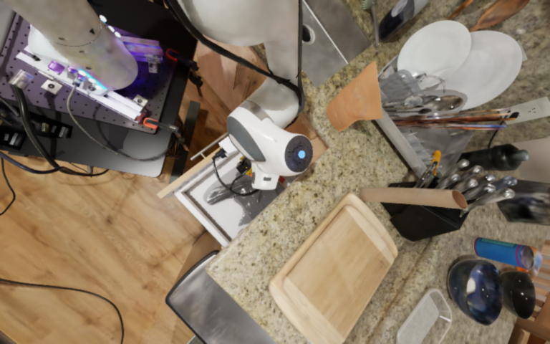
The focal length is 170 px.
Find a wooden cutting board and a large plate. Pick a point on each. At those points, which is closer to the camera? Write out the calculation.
Wooden cutting board: at (326, 293), depth ~ 53.9 cm
Large plate: at (430, 43), depth ~ 61.1 cm
Compare the depths: 53.9 < 61.1
Closer to the camera: wooden cutting board
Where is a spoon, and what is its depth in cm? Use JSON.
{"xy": [417, 100], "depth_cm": 53.7}
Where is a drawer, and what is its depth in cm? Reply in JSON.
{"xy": [185, 188], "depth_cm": 54.7}
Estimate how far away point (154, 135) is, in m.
0.573
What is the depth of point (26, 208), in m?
0.995
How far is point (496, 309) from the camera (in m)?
0.553
